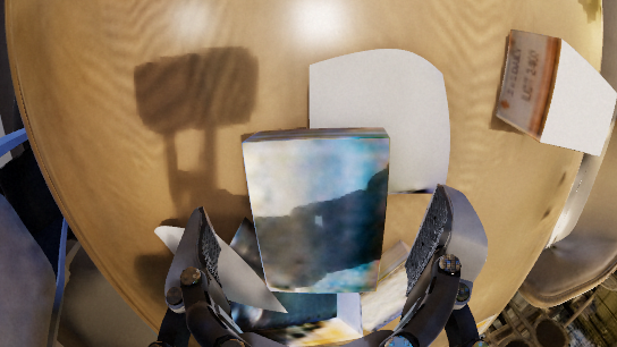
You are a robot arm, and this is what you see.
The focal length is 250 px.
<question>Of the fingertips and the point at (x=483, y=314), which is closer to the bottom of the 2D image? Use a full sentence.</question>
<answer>The point at (x=483, y=314) is nearer the bottom of the 2D image than the fingertips.</answer>
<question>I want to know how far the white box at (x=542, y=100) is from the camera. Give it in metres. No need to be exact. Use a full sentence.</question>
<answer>Looking through the camera, the white box at (x=542, y=100) is about 0.12 m away.</answer>
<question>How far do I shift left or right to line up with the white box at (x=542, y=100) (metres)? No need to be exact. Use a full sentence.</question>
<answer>The lateral offset of the white box at (x=542, y=100) from the gripper fingertips is 0.15 m right.</answer>
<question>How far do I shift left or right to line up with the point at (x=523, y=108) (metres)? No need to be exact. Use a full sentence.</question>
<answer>Taken left-right from the claw, the point at (x=523, y=108) is located 0.15 m right.</answer>
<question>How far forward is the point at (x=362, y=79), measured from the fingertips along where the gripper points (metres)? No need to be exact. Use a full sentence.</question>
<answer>To be level with the point at (x=362, y=79), the gripper must still advance 0.05 m.</answer>
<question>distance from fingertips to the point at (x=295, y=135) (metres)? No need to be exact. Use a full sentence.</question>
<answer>Measured from the fingertips, the point at (x=295, y=135) is 0.03 m away.</answer>
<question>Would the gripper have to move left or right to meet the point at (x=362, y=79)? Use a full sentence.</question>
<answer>Measured against the claw, the point at (x=362, y=79) lies right.</answer>
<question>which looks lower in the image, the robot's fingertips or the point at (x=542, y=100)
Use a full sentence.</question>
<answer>The robot's fingertips are lower in the image.</answer>
